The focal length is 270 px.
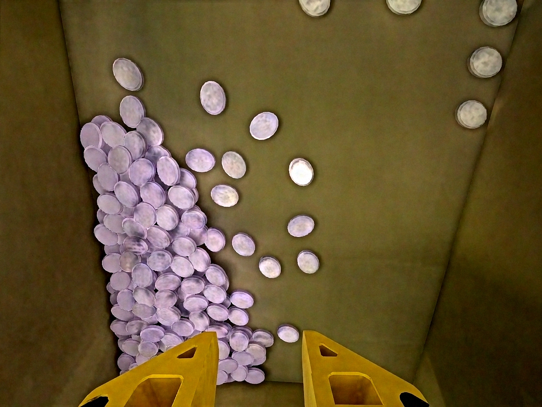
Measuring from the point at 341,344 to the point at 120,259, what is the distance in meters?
0.124

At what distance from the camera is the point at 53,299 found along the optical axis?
0.108m

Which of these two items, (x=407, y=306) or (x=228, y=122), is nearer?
(x=228, y=122)

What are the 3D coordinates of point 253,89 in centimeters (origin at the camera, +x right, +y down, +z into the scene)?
(-0.7, -4.6, 10.8)

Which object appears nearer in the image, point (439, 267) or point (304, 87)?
point (304, 87)

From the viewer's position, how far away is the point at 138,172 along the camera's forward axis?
115mm

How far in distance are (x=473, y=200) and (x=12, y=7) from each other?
0.181m

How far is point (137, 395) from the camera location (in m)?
0.067

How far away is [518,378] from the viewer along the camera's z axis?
0.298 feet

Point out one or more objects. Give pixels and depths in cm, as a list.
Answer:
- cream button (463,112): 10.5 cm

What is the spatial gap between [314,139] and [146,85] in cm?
7.2

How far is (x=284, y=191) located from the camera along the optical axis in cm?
12.2

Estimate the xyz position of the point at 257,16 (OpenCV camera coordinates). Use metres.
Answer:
(-0.005, -0.069, 0.100)

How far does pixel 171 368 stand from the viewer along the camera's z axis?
0.236 ft

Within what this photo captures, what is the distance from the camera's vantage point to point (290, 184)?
4.75 inches

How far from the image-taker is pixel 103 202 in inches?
4.75

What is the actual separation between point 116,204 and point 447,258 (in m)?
0.156

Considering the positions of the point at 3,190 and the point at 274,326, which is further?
the point at 274,326
